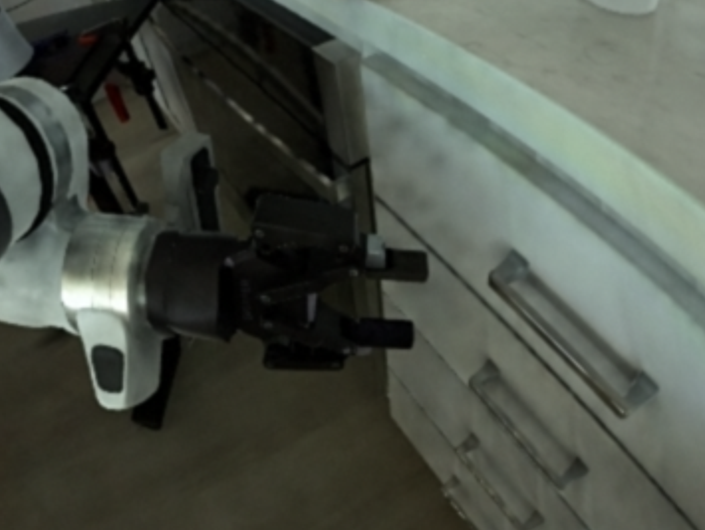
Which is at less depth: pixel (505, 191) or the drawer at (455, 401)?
pixel (505, 191)
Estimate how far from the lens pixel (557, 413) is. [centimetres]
approximately 45.2 cm
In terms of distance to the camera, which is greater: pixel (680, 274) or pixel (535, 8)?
pixel (535, 8)
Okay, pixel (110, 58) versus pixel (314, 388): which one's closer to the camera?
pixel (110, 58)
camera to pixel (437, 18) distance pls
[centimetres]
approximately 32.9 cm
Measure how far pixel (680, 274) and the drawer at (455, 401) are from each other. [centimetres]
approximately 42.3 cm
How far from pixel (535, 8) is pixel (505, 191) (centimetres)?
approximately 12.7 cm
